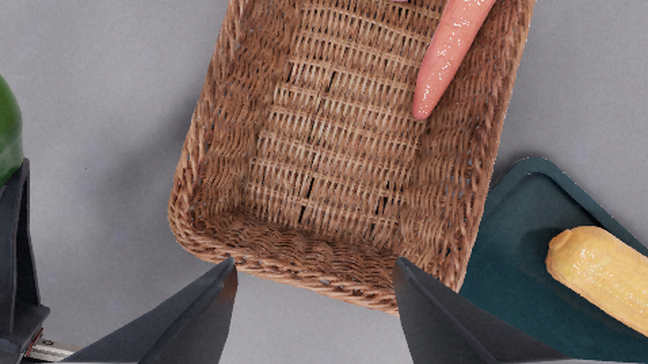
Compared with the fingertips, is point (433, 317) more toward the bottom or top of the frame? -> bottom
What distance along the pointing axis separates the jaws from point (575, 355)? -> 10.5 cm
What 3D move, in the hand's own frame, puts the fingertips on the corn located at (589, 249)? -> right 18.6 cm; down 5.9 cm; forward 10.9 cm
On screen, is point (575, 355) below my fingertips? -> yes
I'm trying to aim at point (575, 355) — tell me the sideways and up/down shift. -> right 20.3 cm; down 15.3 cm
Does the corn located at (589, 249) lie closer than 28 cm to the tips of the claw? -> yes
